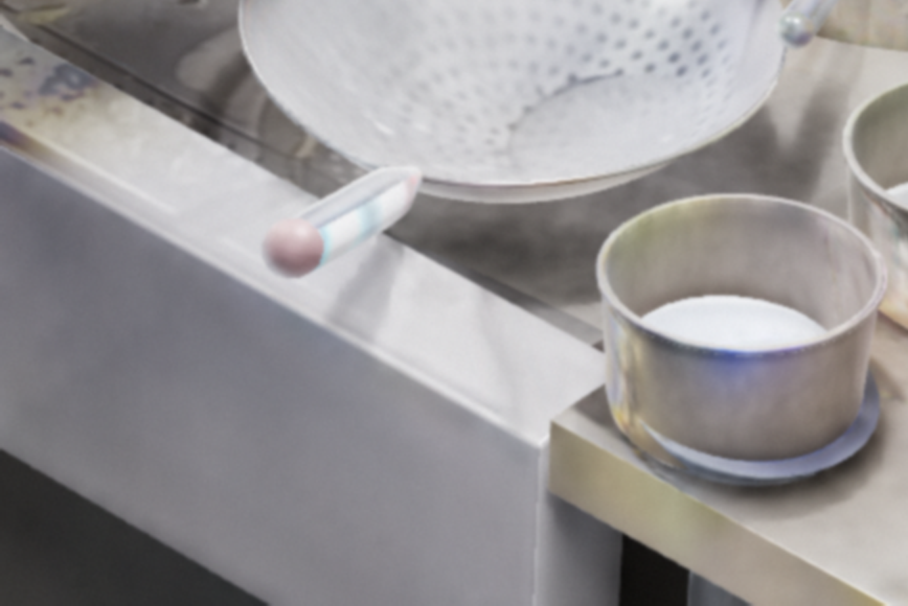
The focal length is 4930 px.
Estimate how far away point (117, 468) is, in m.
2.54
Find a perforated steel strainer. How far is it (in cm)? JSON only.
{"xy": [376, 39], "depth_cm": 259.6}
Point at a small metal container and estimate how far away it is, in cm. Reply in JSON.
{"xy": [688, 367], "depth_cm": 223.4}
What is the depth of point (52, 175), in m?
2.48
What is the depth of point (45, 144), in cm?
249.8
